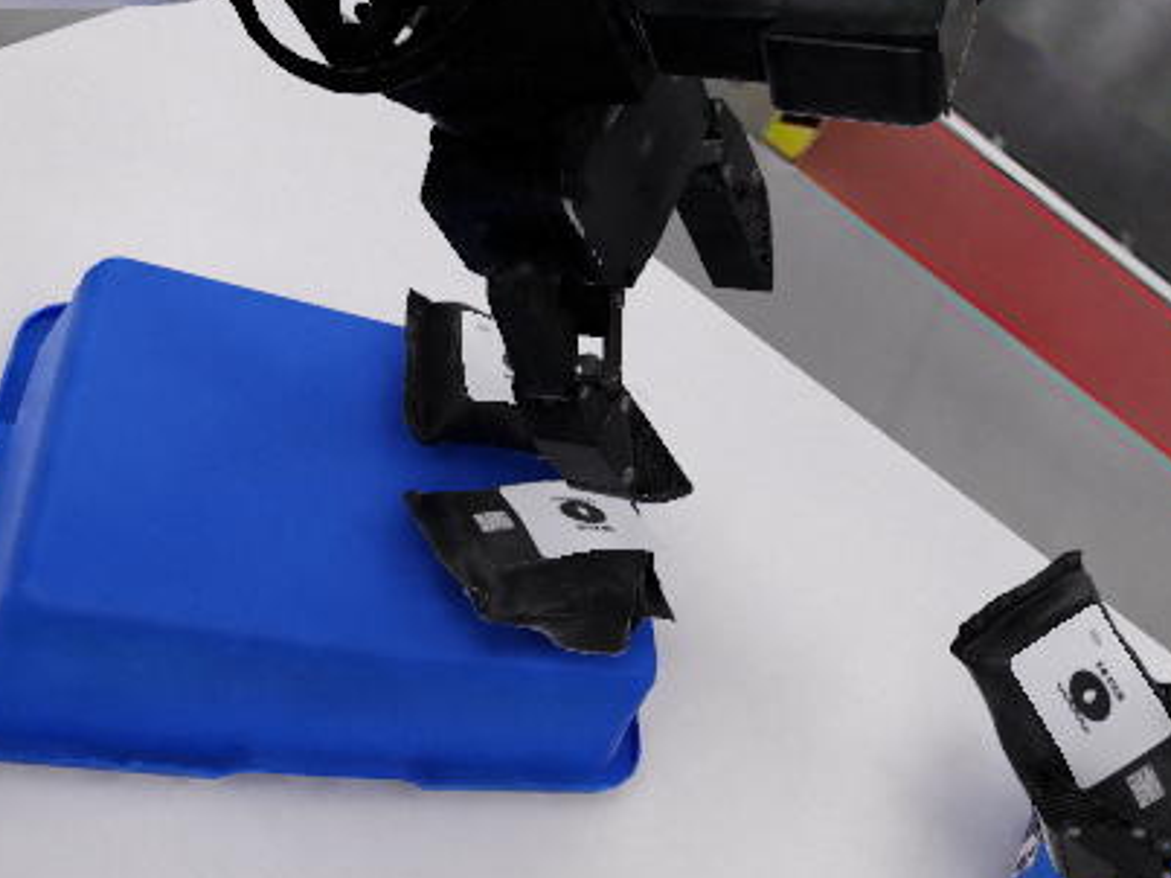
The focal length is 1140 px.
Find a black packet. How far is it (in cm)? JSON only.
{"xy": [1105, 748], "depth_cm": 49.1}
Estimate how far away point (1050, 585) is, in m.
0.53
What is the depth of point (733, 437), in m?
0.79
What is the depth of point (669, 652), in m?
0.65
